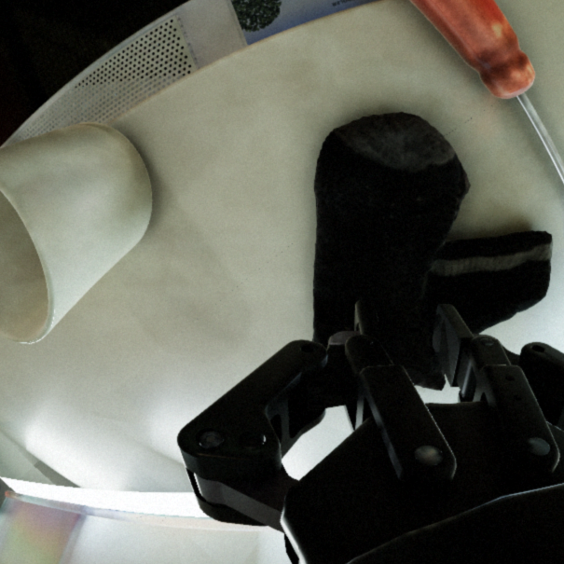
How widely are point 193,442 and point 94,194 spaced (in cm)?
13.2

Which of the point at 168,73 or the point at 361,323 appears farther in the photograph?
the point at 168,73

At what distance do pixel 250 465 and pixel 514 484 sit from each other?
0.057 meters

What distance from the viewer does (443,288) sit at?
199 millimetres

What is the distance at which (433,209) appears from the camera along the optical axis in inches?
6.53

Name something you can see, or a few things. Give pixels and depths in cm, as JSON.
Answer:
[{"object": "white mug", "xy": [17, 252], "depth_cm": 19.5}]

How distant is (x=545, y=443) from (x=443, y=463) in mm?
25

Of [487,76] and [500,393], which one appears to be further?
[487,76]

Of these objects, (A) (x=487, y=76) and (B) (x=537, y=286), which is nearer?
(A) (x=487, y=76)

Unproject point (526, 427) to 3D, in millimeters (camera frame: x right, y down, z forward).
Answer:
(54, 33, 67)

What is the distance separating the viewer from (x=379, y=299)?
20.0 cm

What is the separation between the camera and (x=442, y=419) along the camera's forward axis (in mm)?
84

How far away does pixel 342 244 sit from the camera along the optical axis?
19.8 cm

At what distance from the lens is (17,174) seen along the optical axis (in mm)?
124

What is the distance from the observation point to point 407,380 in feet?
0.295

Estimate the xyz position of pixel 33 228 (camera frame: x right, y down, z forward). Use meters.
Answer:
(-0.097, -0.020, 0.123)

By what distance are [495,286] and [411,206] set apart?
0.223 ft

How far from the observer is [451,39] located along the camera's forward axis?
5.17 inches
